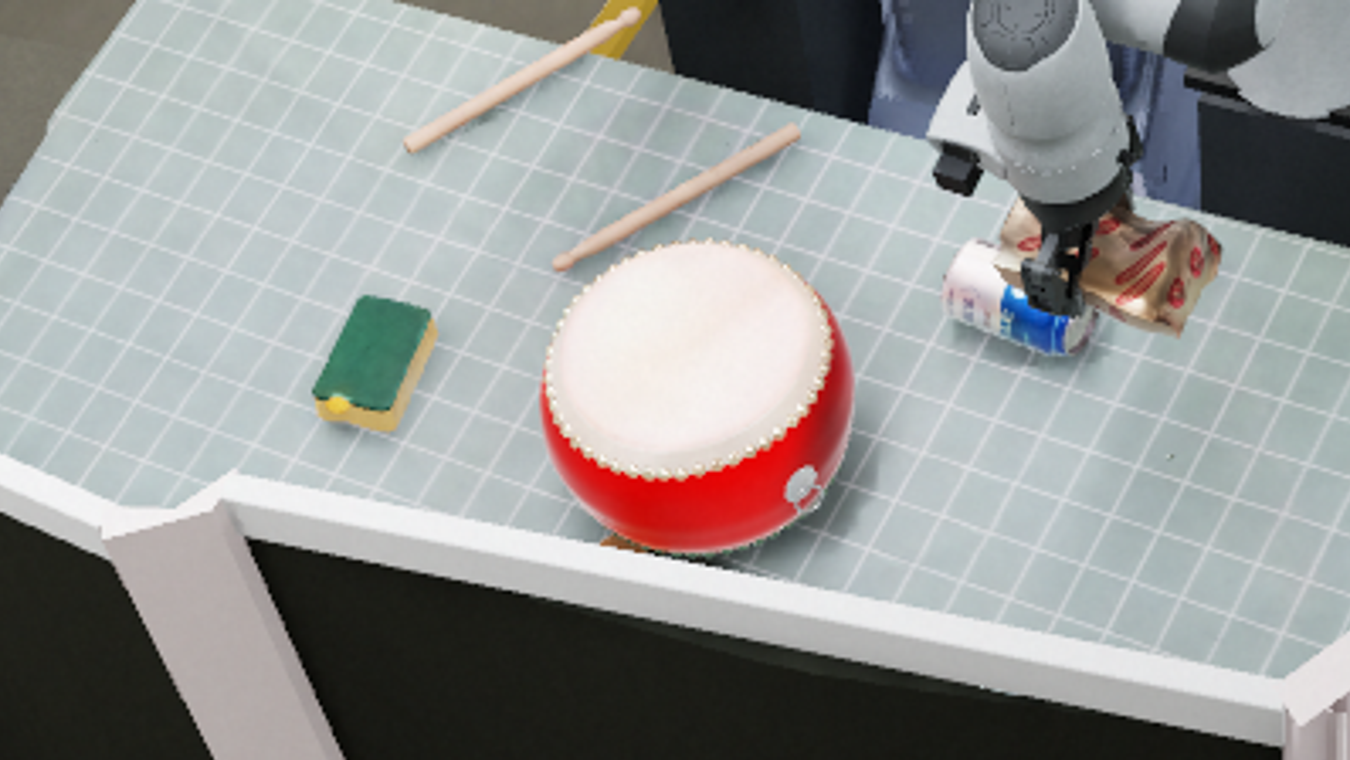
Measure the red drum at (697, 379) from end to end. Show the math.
Actual size ≈ 24.2 cm
Endpoints: (697, 241), (697, 555)
Apparent size = 555 − 241 = 314 px
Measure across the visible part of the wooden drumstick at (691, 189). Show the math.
Actual size ≈ 23.5 cm
Endpoints: (553, 267), (799, 129)
Apparent size = √((799 − 553)² + (267 − 129)²) = 282 px
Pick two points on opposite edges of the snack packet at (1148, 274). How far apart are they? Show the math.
Actual size ≈ 8.3 cm
Endpoints: (1131, 328), (1167, 220)
Apparent size = √((1167 − 1131)² + (328 − 220)²) = 114 px
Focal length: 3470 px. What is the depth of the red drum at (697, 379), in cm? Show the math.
Depth = focal length × actual size ÷ apparent size = 3470 × 24.2 ÷ 314 = 267.4 cm
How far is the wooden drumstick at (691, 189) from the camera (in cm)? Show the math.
Depth = focal length × actual size ÷ apparent size = 3470 × 23.5 ÷ 282 = 289.2 cm
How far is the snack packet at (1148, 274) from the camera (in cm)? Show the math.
Depth = focal length × actual size ÷ apparent size = 3470 × 8.3 ÷ 114 = 252.6 cm
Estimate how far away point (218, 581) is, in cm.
153.1
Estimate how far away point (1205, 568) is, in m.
2.565
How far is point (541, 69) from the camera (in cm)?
293.7
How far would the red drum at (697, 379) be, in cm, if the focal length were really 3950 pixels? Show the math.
Depth = focal length × actual size ÷ apparent size = 3950 × 24.2 ÷ 314 = 304.4 cm
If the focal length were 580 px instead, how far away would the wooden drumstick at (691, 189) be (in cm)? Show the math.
Depth = focal length × actual size ÷ apparent size = 580 × 23.5 ÷ 282 = 48.3 cm
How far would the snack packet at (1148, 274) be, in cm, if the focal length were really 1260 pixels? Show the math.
Depth = focal length × actual size ÷ apparent size = 1260 × 8.3 ÷ 114 = 91.7 cm
